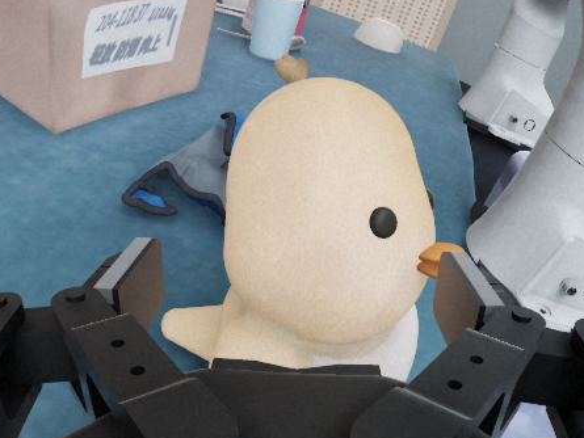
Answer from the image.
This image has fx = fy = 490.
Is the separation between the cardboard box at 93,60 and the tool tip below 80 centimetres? Yes
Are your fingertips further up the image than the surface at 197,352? Yes
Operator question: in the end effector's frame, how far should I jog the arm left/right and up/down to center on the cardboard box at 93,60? 20.6 centimetres to the left and 6.9 centimetres up
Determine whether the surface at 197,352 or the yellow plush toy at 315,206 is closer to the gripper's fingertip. The yellow plush toy at 315,206
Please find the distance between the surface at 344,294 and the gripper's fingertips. 2.6 centimetres
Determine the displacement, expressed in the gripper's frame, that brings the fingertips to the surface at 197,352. 6.2 centimetres to the left, 10.1 centimetres down and 9.6 centimetres forward
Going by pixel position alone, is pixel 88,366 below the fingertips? Yes
